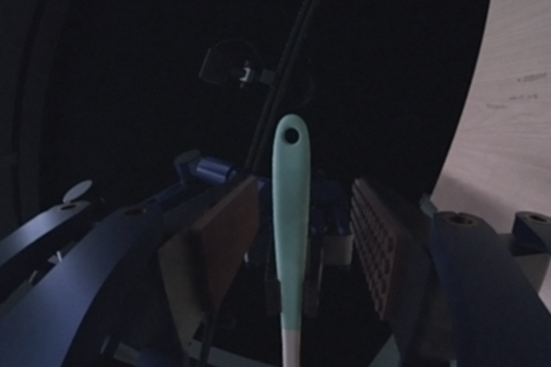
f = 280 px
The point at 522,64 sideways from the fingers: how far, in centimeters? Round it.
25 cm right or so.
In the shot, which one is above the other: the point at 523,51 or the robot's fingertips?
In the shot, the point at 523,51 is above the robot's fingertips.
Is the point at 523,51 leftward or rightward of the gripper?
Hmm, right.
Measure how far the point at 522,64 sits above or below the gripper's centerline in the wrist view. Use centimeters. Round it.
Jog 12 cm up.
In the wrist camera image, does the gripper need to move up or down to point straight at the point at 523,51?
That's a move up.
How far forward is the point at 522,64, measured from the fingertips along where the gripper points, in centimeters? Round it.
Estimated 17 cm.
